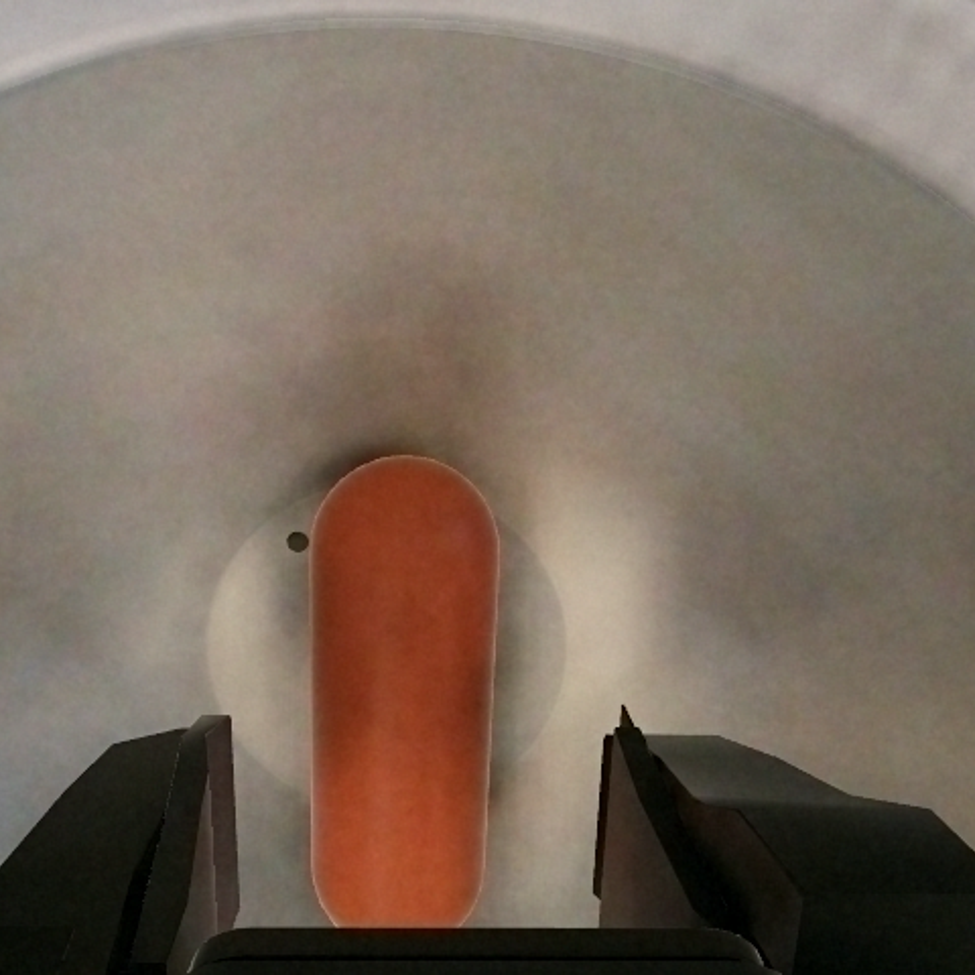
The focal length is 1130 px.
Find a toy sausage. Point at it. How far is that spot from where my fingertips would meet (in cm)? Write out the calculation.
Where the fingertips would meet: pixel (416, 793), depth ≈ 12.3 cm
Toy sausage: pixel (397, 640), depth ≈ 12.3 cm
Forward = object depth − fingertip depth = 12.3 − 12.3 = 0.0 cm
Right of the fingertips ≈ -0.2 cm
Down from the fingertips ≈ -1.7 cm
Total distance = √(forward² + right² + down²) = √(0.0² + (-0.2)² + (-1.7)²) = 1.7 cm
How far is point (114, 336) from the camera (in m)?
0.12
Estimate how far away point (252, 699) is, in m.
0.15
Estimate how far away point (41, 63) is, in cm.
7.4
